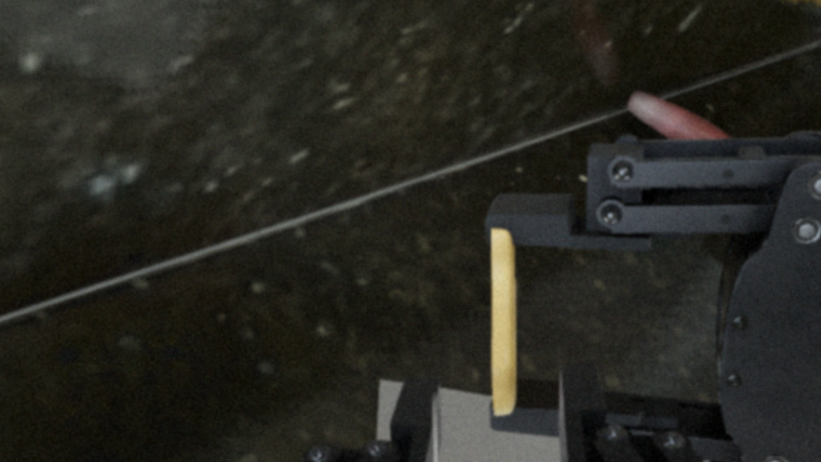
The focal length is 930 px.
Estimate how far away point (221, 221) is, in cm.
42.3
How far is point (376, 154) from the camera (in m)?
0.469
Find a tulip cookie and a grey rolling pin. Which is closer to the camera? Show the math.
Tulip cookie: at (509, 372), depth ≈ 21.3 cm
Grey rolling pin: at (659, 113), depth ≈ 60.1 cm
Comparison: 21.3 < 60.1
Closer to the camera: tulip cookie
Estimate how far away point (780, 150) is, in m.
0.211
